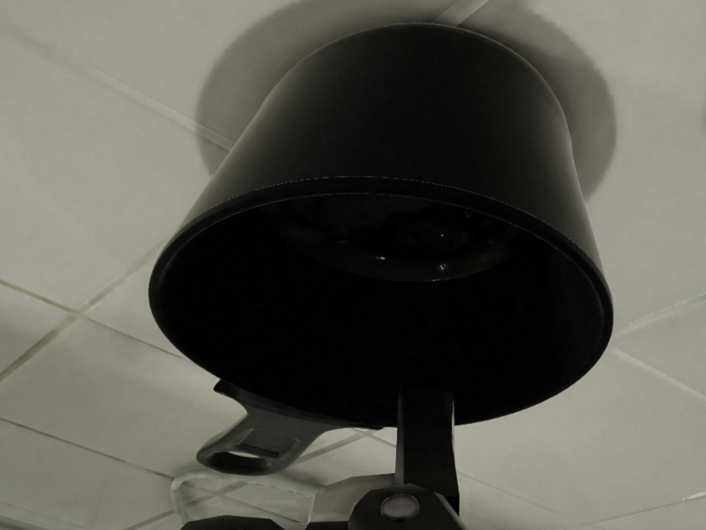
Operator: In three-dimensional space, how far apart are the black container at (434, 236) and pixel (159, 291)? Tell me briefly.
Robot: Approximately 6.8 cm.
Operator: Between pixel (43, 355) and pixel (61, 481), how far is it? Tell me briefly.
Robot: Roughly 13.4 cm in a straight line.
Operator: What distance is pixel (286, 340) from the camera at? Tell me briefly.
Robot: Looks like 24.6 cm.
